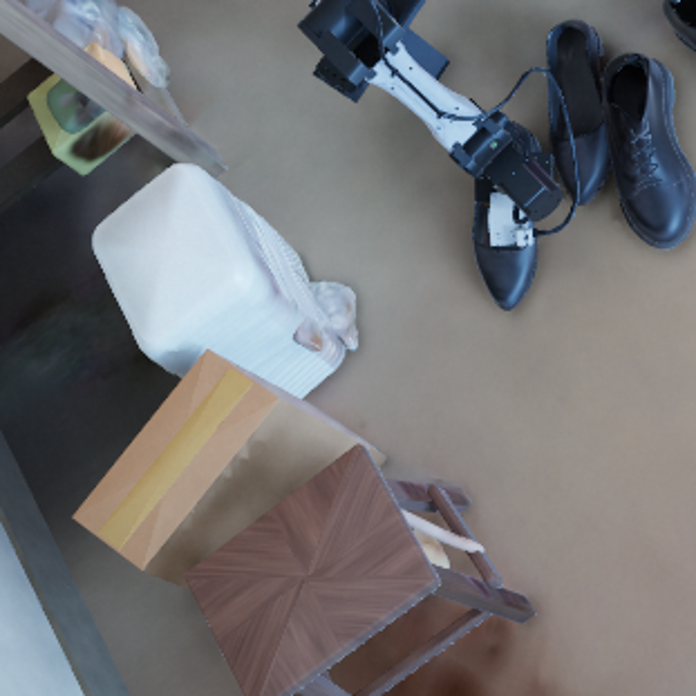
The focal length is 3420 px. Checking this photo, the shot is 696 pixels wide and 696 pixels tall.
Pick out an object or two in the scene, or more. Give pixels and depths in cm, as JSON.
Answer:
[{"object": "small stool", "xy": [274, 625], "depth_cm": 425.4}]

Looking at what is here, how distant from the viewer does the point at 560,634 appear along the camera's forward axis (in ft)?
14.525

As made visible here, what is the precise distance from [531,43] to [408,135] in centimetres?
21.6

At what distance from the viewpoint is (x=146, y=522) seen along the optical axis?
441.8 cm

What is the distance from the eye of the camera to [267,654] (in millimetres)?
4247

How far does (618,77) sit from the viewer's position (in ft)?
15.042

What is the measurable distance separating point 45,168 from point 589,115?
809 mm

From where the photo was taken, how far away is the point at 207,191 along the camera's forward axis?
452.4cm

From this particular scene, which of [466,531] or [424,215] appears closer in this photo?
[466,531]

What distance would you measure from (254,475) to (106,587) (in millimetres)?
440

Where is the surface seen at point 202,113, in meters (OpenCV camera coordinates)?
(-0.210, -0.339, 4.938)

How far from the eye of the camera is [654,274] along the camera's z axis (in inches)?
177.56

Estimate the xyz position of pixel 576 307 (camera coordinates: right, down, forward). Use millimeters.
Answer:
(304, -54, 4552)

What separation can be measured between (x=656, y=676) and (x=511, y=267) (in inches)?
23.70

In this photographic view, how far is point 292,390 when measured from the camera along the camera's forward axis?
4.697 meters

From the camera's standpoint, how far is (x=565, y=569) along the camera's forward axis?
14.601ft

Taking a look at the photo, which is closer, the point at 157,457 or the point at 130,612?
the point at 157,457
